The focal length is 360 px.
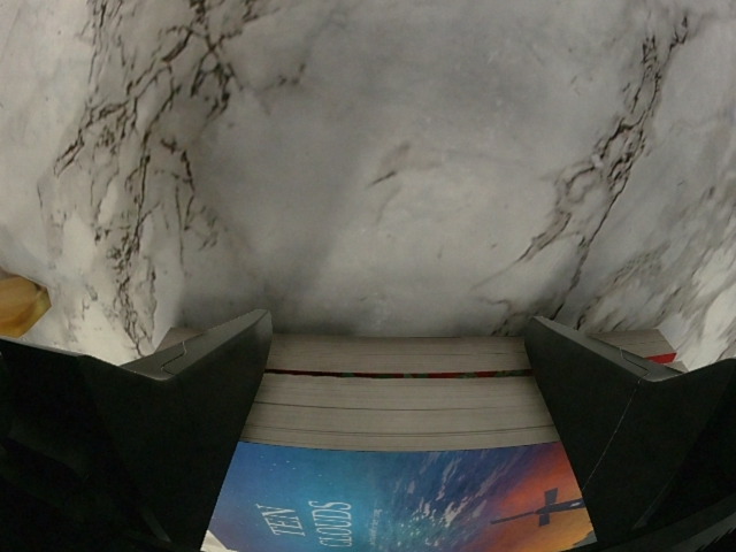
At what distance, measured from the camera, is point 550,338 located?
0.094 m

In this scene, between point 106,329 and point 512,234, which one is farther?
point 106,329

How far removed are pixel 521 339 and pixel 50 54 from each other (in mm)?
190

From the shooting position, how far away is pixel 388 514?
0.371ft

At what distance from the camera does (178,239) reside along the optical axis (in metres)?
0.105

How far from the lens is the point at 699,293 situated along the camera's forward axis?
11.1 cm

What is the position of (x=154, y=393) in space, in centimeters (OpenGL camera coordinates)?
(-3.6, -2.0, -5.2)

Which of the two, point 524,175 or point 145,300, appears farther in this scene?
point 145,300

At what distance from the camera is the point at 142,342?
13.0cm

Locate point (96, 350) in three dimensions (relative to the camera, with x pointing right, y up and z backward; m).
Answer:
(-0.127, -0.035, -0.135)

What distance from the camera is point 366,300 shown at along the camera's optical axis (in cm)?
11.5

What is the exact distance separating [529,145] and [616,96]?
3.2cm

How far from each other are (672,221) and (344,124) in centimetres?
11.4

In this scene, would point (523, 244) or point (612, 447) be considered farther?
point (523, 244)

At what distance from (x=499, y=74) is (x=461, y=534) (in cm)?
17.1

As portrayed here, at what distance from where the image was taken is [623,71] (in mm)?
73

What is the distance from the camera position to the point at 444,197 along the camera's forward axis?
0.096 m
